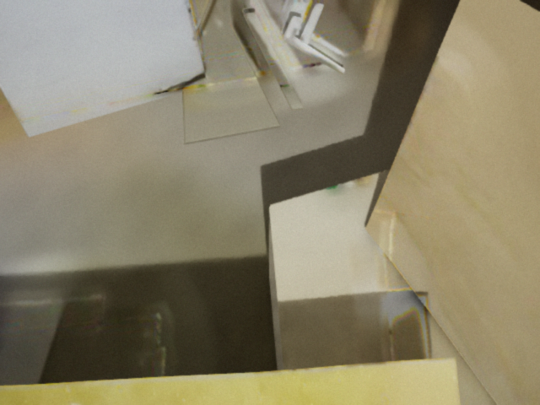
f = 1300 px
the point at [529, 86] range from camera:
1.5 meters
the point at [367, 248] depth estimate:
1.6 meters
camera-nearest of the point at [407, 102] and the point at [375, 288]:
The point at [375, 288]
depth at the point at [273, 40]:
2.1 meters
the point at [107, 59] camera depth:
1.9 meters
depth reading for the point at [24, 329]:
1.9 meters
